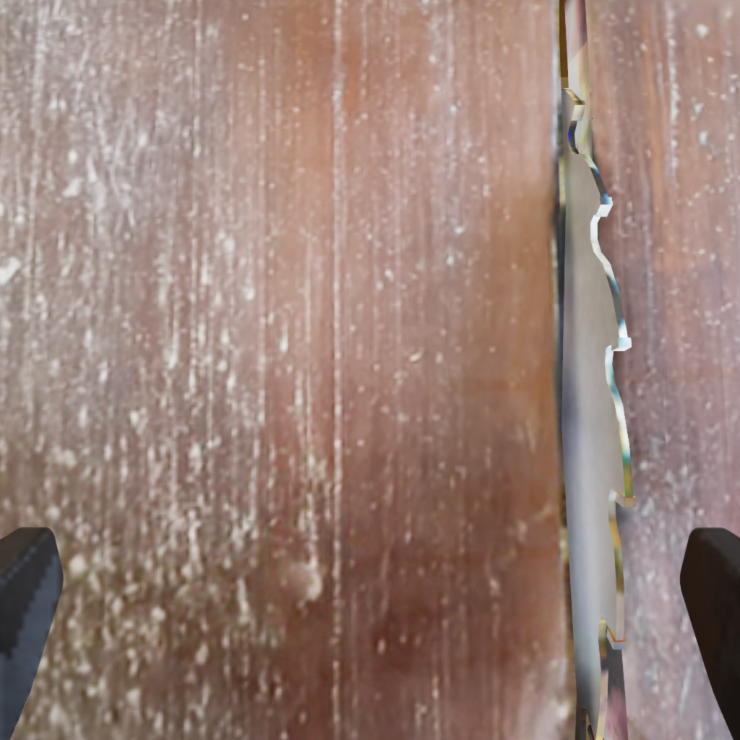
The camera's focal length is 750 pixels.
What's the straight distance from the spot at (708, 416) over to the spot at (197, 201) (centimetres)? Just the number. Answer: 16.3
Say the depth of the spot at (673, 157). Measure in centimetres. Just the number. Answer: 22.7
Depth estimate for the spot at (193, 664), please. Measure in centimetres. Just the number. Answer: 20.8
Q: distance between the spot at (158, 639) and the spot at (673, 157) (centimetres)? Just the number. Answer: 20.7
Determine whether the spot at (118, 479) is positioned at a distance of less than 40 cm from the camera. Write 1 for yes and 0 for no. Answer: 1
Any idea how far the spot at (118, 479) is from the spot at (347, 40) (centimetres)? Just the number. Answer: 14.8
